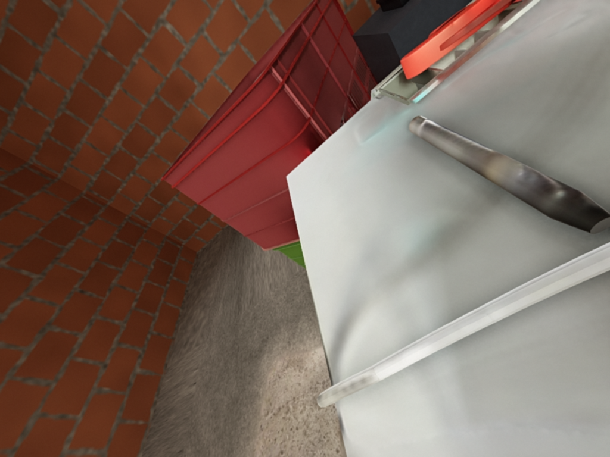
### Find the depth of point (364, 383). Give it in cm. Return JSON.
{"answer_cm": 7.1}

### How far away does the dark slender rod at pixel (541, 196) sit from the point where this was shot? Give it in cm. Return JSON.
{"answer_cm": 7.4}

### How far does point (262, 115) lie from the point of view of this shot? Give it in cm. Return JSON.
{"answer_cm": 32.4}

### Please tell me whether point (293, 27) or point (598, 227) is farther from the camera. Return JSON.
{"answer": "point (293, 27)"}

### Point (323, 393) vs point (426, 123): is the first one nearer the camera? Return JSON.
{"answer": true}

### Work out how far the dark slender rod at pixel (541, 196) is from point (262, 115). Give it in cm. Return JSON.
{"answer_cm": 31.8}

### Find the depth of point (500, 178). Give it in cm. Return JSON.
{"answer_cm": 8.7}

